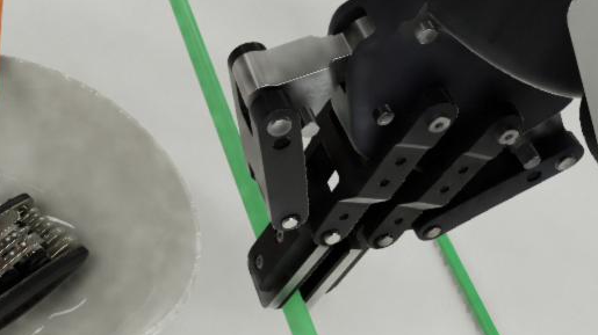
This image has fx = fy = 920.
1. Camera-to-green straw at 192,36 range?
Roughly 39.3 cm.
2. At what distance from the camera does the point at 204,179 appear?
The camera is 54.2 cm from the point at 204,179.
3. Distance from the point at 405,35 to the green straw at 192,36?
Around 18.0 cm.
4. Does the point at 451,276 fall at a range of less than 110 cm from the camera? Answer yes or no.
Yes.
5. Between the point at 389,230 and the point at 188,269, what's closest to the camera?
Pretty sure it's the point at 389,230.
